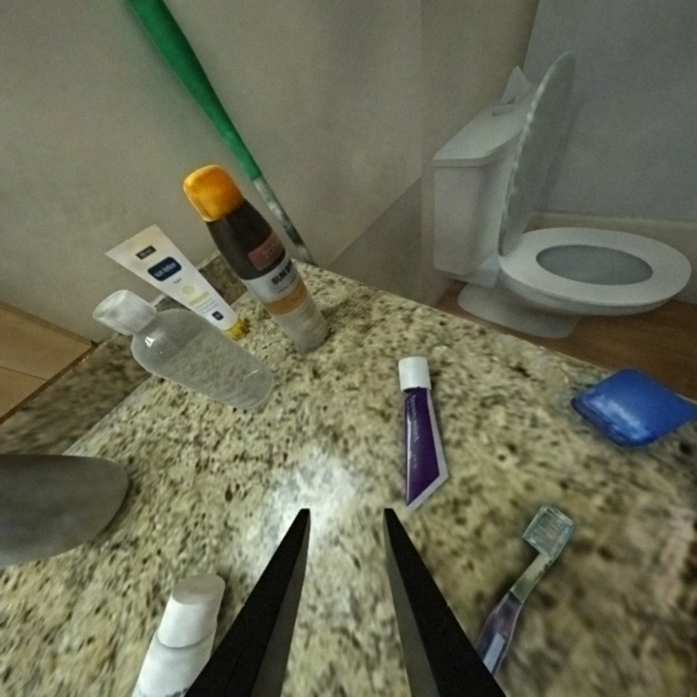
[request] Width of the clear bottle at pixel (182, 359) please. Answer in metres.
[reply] 0.062 metres
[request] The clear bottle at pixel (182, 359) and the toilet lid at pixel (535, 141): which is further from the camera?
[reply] The toilet lid
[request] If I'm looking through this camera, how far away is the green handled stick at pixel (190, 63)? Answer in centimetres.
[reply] 22.8 centimetres
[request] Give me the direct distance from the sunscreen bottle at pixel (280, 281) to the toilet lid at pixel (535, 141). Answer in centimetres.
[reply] 89.3 centimetres
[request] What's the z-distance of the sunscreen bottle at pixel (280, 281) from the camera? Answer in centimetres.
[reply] 19.9 centimetres
